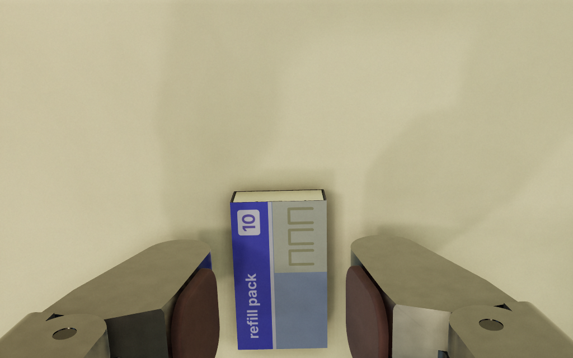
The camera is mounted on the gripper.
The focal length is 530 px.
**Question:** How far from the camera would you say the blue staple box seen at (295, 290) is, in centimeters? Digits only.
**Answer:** 18.3

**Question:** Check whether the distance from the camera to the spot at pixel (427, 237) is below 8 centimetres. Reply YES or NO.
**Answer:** NO

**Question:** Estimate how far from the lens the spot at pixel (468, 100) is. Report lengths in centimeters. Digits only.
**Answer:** 18.0

